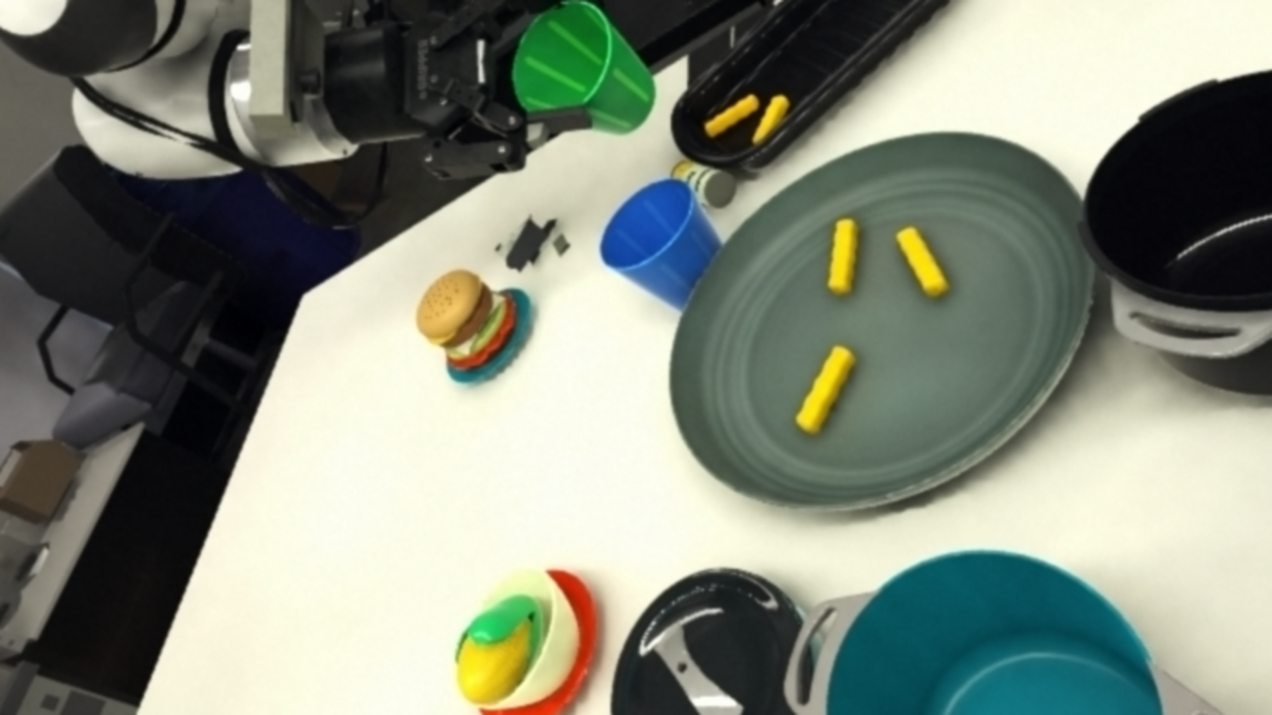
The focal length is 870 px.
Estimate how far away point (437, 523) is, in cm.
67.9
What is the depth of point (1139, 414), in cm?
39.6
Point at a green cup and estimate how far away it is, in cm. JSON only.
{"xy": [554, 53], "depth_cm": 60.2}
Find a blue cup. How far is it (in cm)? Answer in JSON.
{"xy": [682, 236], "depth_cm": 56.4}
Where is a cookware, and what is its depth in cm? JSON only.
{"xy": [731, 624], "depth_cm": 42.7}
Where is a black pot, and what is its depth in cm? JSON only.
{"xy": [1241, 227], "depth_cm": 41.0}
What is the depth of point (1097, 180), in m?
0.38
